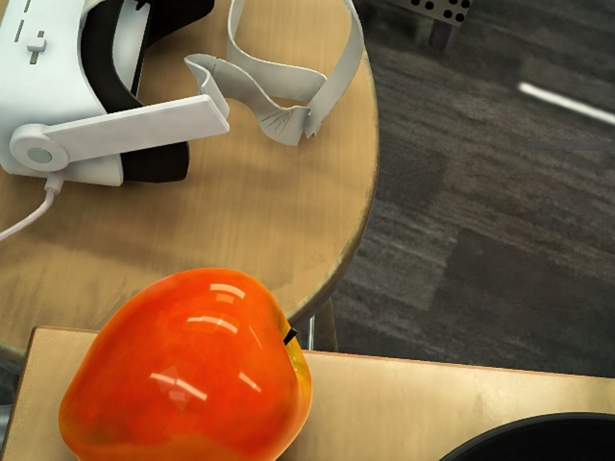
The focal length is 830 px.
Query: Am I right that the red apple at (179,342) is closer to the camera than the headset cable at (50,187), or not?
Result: yes
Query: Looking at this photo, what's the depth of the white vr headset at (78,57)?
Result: roughly 0.466 metres
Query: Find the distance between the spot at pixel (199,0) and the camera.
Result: roughly 0.567 metres
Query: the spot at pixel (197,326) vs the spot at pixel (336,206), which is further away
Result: the spot at pixel (336,206)
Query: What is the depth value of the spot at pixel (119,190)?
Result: roughly 0.520 metres
